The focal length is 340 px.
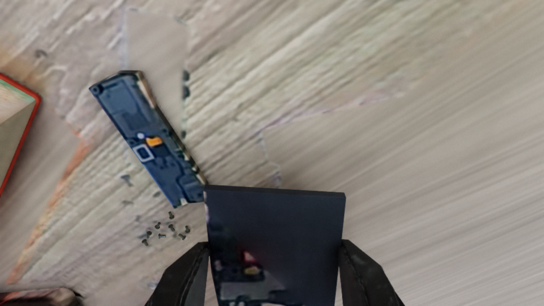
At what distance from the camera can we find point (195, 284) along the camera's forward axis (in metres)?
0.096

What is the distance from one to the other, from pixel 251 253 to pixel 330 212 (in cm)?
3.1

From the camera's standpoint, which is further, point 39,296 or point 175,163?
point 39,296

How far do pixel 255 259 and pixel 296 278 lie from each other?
0.68 inches

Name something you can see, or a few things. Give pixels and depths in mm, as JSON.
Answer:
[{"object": "dark phone cover", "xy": [304, 225], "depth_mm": 109}, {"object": "dark phone module", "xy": [185, 178], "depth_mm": 152}]

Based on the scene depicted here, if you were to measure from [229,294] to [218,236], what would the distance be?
0.096 ft

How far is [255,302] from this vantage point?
12.8cm

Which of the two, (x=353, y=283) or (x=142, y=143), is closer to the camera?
(x=353, y=283)

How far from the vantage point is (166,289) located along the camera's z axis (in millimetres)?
87

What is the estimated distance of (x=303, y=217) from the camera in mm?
107

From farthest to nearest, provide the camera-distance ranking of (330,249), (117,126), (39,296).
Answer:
(39,296), (117,126), (330,249)

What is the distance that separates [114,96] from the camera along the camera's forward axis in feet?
0.431

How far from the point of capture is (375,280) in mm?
89

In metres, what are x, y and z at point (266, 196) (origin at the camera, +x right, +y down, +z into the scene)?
(-0.002, 0.013, 0.102)

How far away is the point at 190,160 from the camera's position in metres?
0.148

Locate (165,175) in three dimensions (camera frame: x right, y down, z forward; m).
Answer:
(-0.047, 0.010, 0.151)

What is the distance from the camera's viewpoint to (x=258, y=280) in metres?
0.122

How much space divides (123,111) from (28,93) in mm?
36
